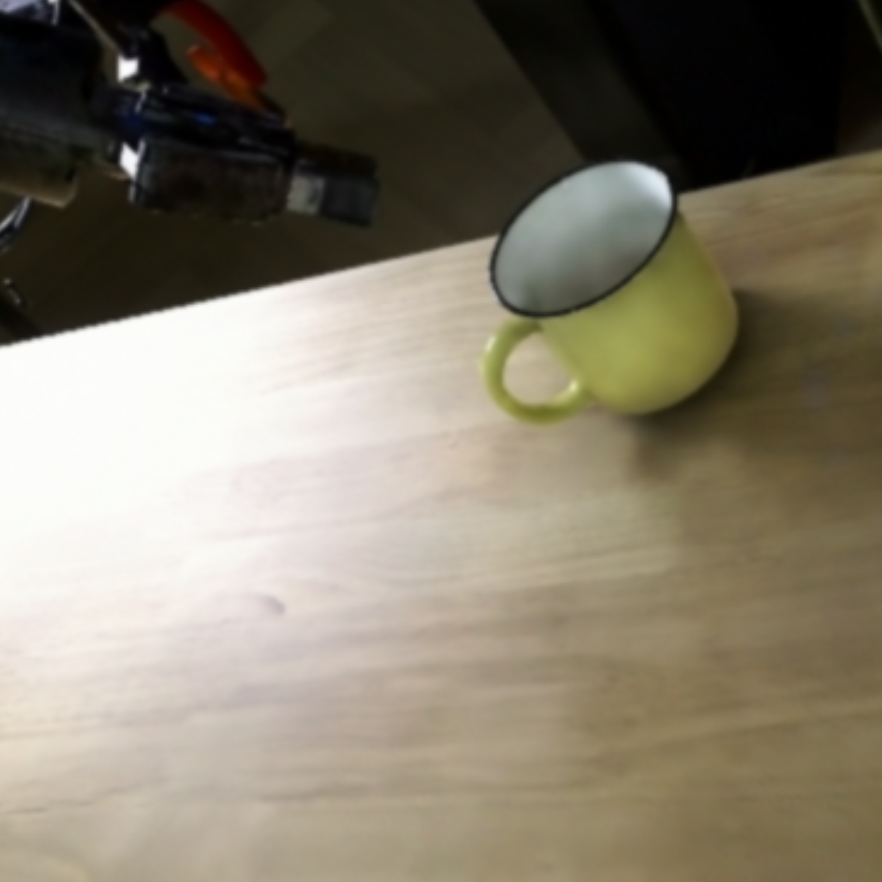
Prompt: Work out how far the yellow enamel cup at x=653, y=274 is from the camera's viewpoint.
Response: 76.8 centimeters.

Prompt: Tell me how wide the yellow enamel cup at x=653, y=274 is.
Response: 11.4 centimeters.

